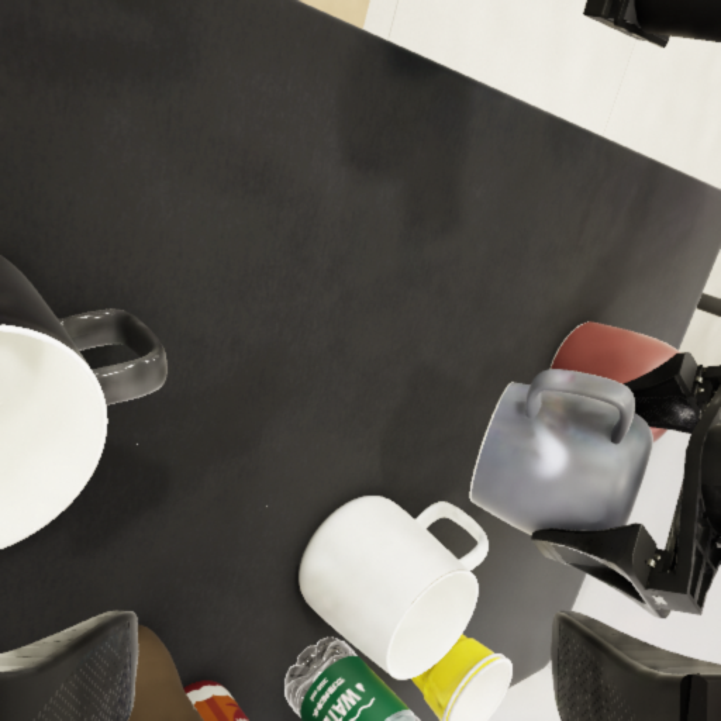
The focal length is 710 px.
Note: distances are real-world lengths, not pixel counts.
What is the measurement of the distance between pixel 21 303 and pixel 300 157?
0.174 metres

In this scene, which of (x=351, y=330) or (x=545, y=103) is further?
(x=545, y=103)

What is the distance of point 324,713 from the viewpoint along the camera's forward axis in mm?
491

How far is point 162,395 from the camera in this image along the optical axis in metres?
0.362

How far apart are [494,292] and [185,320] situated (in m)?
0.246

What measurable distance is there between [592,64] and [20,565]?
1731mm

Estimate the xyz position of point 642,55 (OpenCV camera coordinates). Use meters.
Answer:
(0.724, -0.782, 1.817)

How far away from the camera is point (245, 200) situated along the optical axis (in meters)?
0.349

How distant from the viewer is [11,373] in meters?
0.300

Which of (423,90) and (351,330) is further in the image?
(351,330)

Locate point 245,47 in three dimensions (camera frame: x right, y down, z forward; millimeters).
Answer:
(-52, -141, 319)

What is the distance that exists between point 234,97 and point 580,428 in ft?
0.821

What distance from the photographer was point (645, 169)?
1.914 feet

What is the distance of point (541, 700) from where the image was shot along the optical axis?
834mm

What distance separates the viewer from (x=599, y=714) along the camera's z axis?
140mm

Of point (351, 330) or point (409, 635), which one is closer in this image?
point (351, 330)

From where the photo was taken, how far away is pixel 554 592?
811 mm
